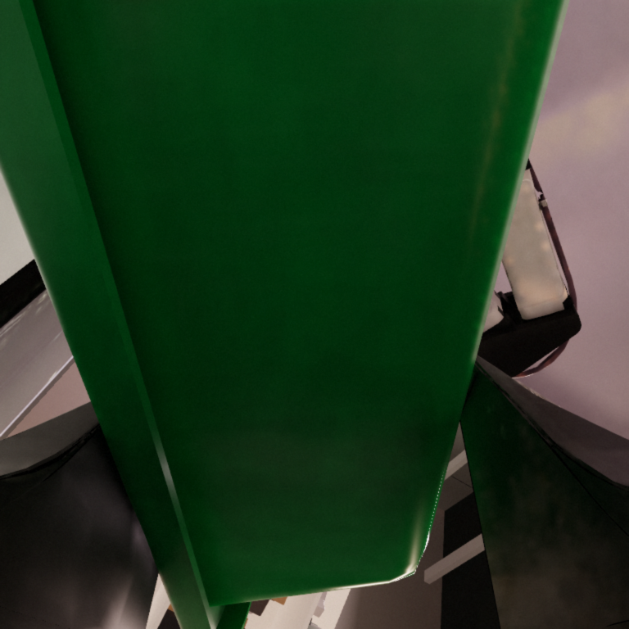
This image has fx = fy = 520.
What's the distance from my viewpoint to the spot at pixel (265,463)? 4.5 inches
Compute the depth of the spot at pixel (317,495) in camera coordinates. 4.8 inches
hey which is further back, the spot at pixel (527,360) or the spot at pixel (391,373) The spot at pixel (527,360)
